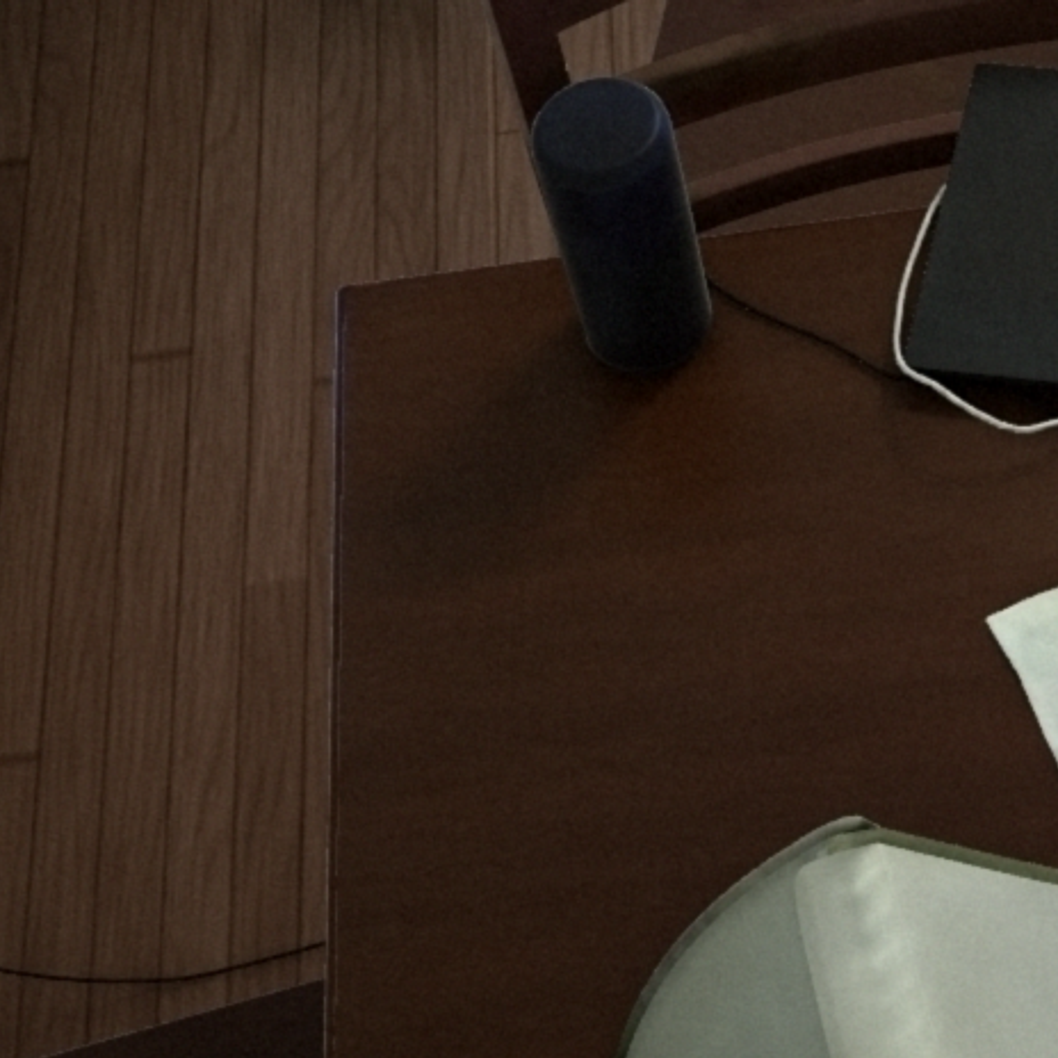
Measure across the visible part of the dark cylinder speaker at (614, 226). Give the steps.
Real span ≈ 7.8 cm
Edges: (556, 243), (690, 205)
Apparent span = sqrt((690 - 556)^2 + (243 - 205)^2) = 139 px
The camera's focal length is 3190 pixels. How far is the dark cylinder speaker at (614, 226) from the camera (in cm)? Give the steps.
Depth = focal length * real span / apparent span = 3190 * 7.8 / 139 = 179.0 cm
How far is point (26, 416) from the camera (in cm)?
290.3
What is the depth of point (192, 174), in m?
3.040
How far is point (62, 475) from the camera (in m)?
2.859
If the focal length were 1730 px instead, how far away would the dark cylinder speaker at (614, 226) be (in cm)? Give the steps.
Depth = focal length * real span / apparent span = 1730 * 7.8 / 139 = 97.1 cm
